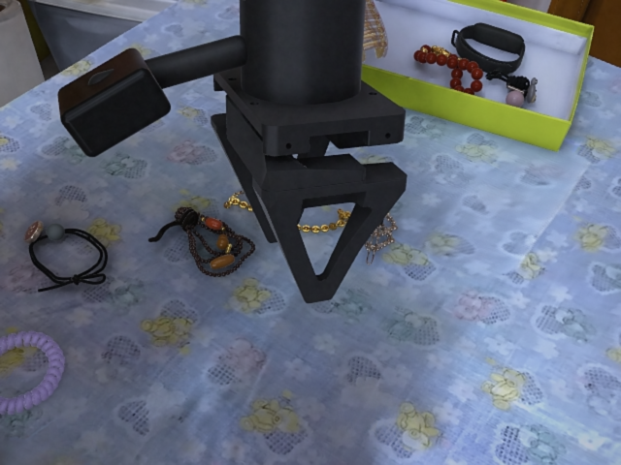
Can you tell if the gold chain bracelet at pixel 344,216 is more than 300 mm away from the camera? yes
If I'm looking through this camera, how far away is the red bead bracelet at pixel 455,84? about 628 mm
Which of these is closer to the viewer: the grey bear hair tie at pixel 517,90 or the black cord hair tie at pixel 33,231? the black cord hair tie
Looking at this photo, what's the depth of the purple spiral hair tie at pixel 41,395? about 413 mm
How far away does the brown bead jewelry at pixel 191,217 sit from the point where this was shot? about 504 mm
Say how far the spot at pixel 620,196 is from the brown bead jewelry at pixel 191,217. about 341 mm
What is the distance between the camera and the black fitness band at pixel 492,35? about 676 mm
